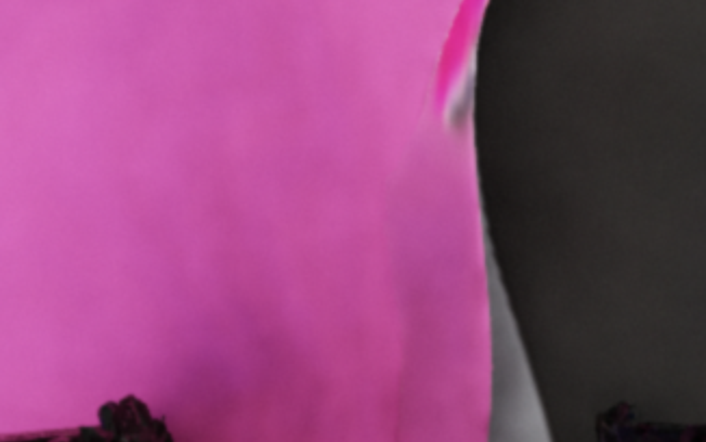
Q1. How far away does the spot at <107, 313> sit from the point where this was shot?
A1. 8.8 cm.

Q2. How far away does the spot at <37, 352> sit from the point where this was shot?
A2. 9.3 cm.

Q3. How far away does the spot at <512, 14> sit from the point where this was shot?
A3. 9.7 cm.

